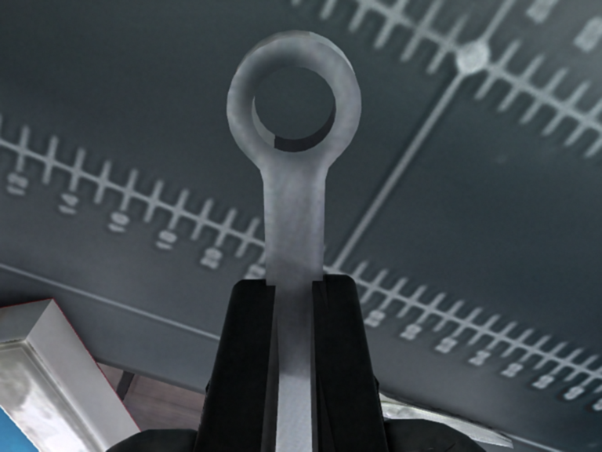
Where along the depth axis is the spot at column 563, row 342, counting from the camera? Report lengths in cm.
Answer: 22.8 cm
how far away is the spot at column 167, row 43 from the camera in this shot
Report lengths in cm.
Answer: 15.6 cm
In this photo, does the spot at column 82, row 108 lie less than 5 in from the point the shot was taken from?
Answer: No
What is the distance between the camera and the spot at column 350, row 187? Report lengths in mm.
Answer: 184 mm
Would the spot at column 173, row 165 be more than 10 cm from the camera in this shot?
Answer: Yes
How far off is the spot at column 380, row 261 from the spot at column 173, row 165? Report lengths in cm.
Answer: 9.4 cm
